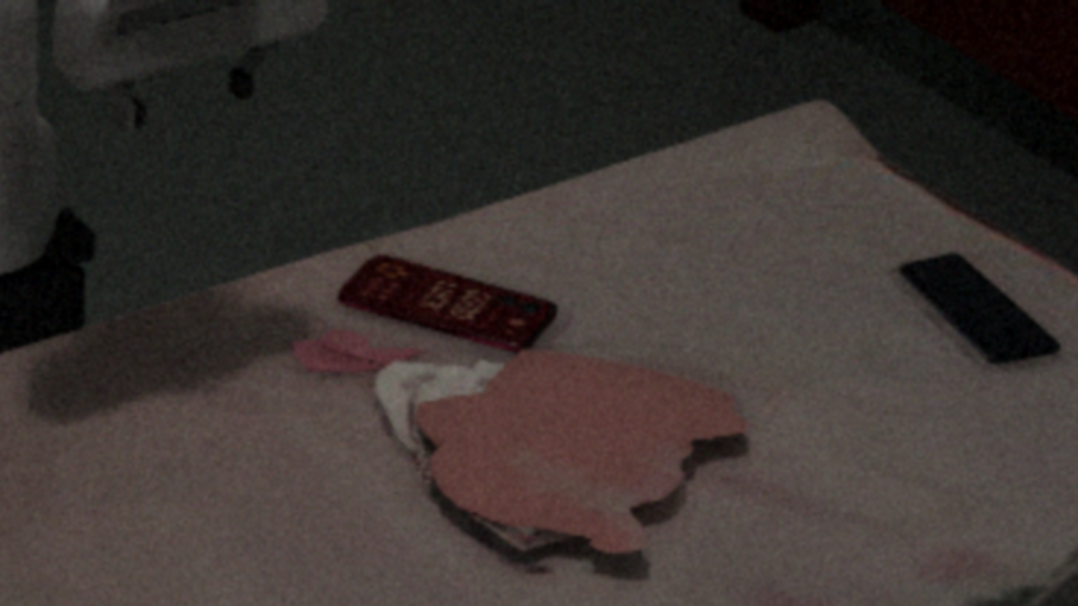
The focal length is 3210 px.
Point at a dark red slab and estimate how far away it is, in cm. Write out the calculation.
Pixel: (379, 273)
Opposite edges: (351, 276), (546, 330)
Apparent span = √((546 - 351)² + (330 - 276)²) = 202 px
Physical span ≈ 16.6 cm
Depth = focal length · physical span / apparent span = 3210 · 16.6 / 202 = 263.8 cm
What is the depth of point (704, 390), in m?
2.467
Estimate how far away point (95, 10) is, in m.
2.116
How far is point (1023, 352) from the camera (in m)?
2.537
